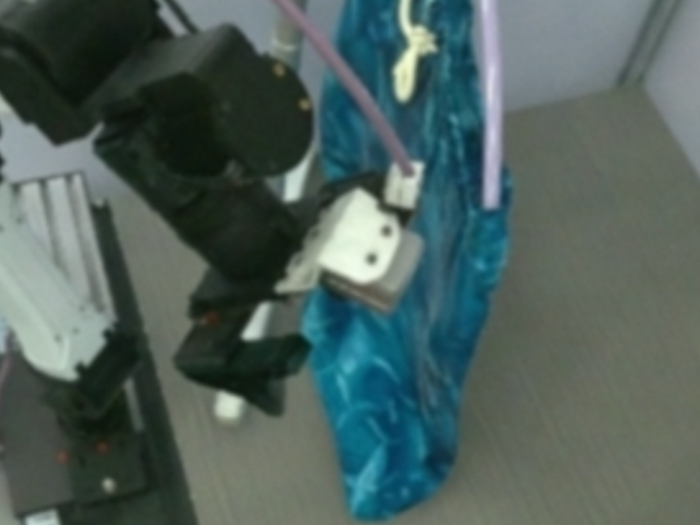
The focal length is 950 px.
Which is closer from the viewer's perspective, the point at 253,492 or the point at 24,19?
the point at 24,19

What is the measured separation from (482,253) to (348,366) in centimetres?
39.2

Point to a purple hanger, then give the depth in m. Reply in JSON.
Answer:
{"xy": [490, 75], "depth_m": 0.650}

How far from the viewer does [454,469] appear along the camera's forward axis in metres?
0.972

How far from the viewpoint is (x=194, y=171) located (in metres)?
0.469

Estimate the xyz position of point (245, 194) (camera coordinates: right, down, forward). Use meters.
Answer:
(-0.056, -0.036, 0.521)

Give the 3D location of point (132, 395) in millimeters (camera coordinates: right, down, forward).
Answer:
(-228, 140, 990)

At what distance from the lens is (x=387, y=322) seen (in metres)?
1.026

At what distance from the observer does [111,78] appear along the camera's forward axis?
507mm

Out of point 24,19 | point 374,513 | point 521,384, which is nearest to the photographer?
point 24,19

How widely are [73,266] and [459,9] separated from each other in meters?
0.545

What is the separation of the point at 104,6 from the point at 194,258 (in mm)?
633

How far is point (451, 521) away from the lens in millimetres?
941

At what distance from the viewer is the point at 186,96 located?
17.54 inches

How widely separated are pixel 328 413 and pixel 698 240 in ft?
1.670

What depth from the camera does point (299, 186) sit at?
1130 millimetres

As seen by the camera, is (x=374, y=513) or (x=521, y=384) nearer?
(x=374, y=513)

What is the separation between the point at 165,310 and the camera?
1.051 m
